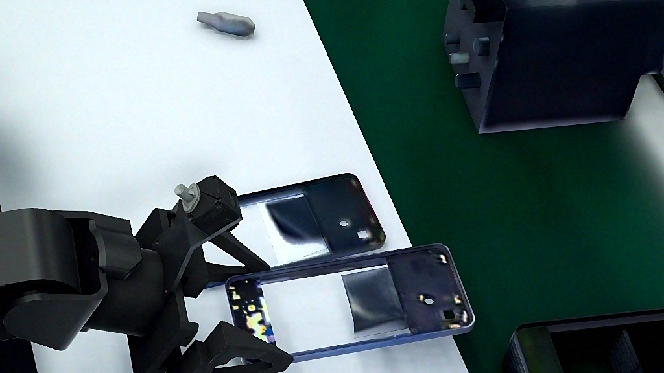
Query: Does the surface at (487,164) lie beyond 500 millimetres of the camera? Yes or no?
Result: Yes.
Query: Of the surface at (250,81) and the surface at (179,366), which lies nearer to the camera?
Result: surface at (179,366)
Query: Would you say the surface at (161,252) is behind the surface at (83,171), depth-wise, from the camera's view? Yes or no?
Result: No.
